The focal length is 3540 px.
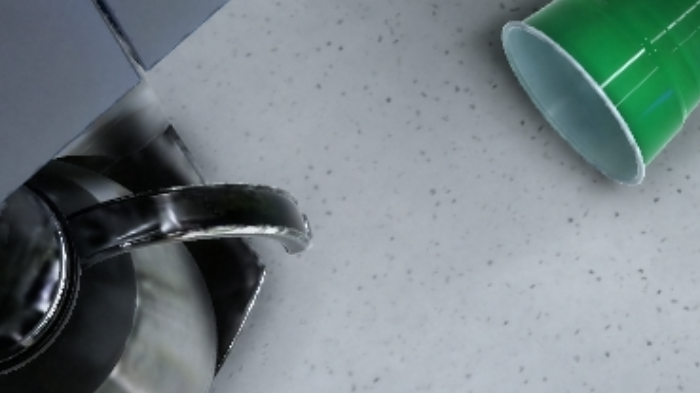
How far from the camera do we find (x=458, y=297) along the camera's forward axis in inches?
63.61

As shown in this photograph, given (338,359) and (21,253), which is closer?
(21,253)

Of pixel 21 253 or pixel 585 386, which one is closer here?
pixel 21 253

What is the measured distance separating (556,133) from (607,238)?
0.178 ft

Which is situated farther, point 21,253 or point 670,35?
point 670,35

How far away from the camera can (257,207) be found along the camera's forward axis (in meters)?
1.474

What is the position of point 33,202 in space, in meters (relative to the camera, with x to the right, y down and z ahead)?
(-0.127, 0.002, 1.425)

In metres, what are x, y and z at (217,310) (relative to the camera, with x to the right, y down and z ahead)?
(-0.060, 0.052, 1.611)

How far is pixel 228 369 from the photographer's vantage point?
161.8 centimetres

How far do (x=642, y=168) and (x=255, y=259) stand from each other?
0.184 metres

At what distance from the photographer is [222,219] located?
57.24 inches

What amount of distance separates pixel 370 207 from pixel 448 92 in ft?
0.213

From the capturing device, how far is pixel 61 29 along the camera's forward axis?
0.967 metres

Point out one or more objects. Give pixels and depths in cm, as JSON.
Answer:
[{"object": "green plastic cup", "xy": [642, 69], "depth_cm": 154.7}, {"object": "steel coffee carafe", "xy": [154, 374], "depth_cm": 150.7}]

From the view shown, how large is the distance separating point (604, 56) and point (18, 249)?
285 mm

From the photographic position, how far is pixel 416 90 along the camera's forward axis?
5.371 feet

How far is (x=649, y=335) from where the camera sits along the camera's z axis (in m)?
1.605

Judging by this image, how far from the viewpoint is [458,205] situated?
1.624m
